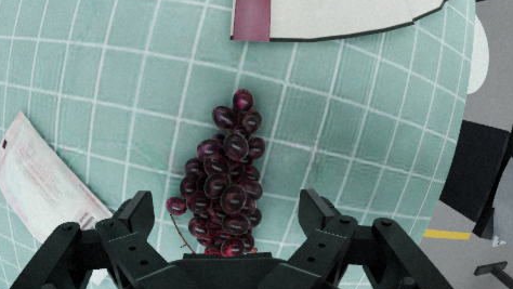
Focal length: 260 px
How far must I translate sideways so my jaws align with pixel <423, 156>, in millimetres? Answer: Right: 203 millimetres
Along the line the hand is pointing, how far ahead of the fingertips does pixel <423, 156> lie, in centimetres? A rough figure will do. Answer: 7 centimetres
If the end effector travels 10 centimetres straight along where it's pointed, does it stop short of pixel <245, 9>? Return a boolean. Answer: False
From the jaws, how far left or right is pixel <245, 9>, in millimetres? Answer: Right: 15 millimetres
